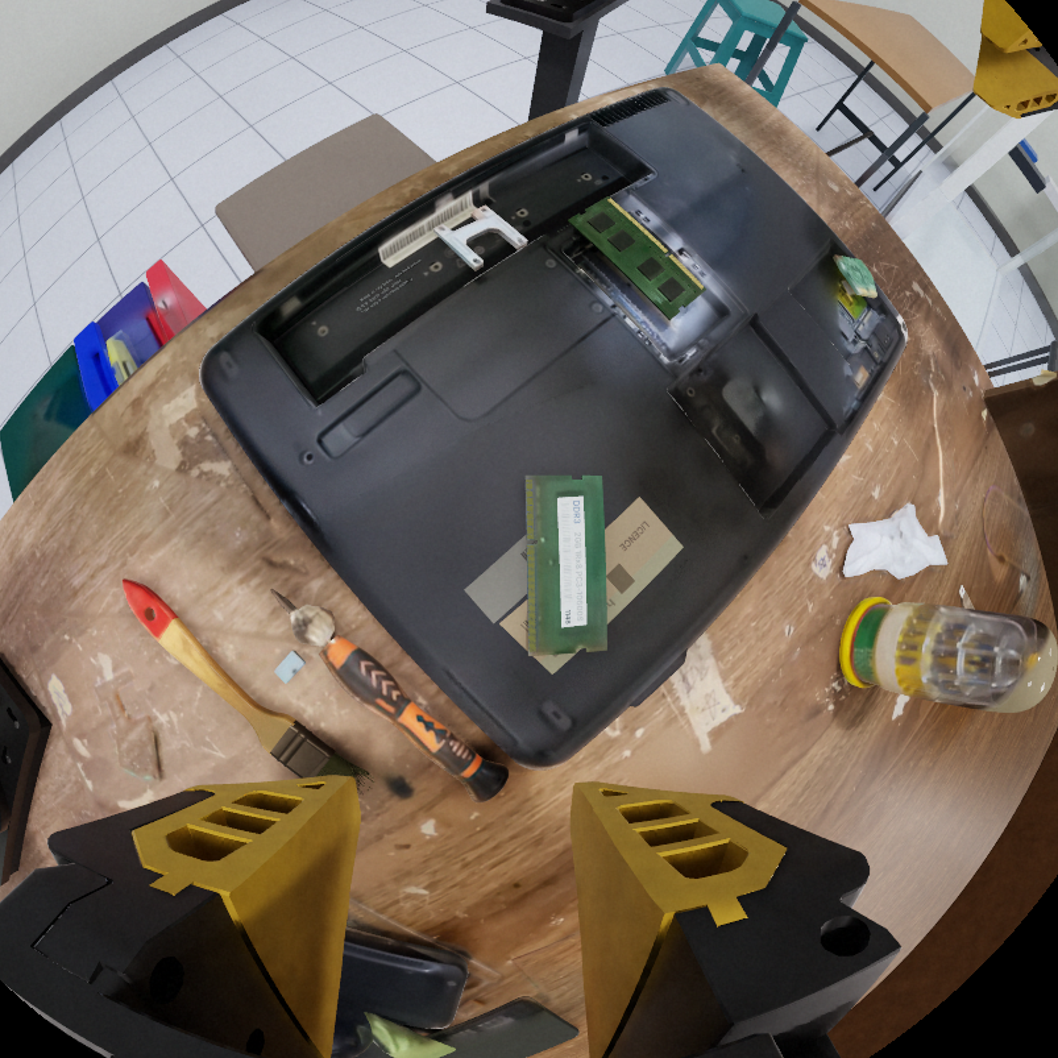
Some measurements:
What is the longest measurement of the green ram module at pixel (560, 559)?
around 6.8 cm
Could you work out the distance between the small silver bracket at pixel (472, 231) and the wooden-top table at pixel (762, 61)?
around 105.8 cm
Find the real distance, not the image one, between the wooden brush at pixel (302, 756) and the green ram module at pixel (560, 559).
around 14.5 cm
